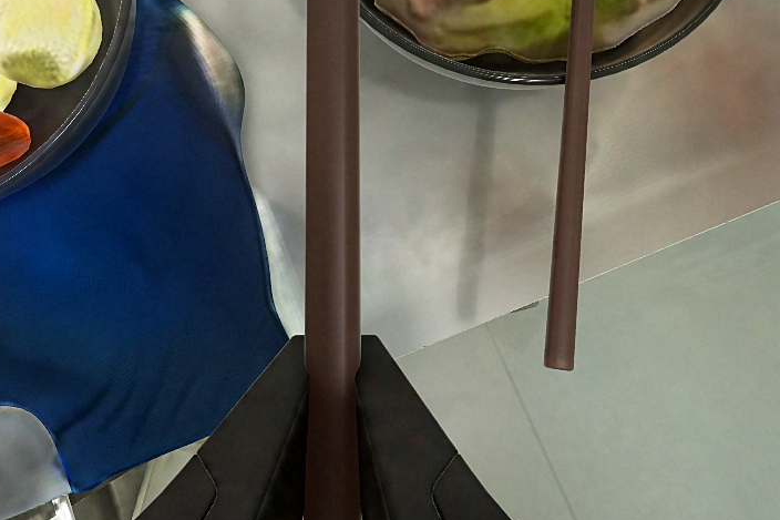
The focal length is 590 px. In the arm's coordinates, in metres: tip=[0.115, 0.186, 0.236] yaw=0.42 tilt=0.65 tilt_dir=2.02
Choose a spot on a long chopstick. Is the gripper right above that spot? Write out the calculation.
Long chopstick: at (568, 251)
Where the gripper would land: (352, 337)
Offset right in the image ≈ 0.079 m
Offset up in the image ≈ 0.033 m
Image right, in the arm's axes = (cos(yaw), sin(yaw)) = (cos(0.42), sin(0.42)) = (0.913, 0.408)
Image up, in the arm's axes = (-sin(yaw), cos(yaw)) = (-0.408, 0.913)
Move = offset right × image right + offset up × image up = 0.079 × (0.913, 0.408) + 0.033 × (-0.408, 0.913) = (0.059, 0.062) m
New position = tip + move = (0.115, 0.186) + (0.059, 0.062) = (0.174, 0.248) m
Distance to move = √(0.059² + 0.062²) = 0.086 m
Lined up (within 0.02 m)? 0.086 ≥ 0.02, so no
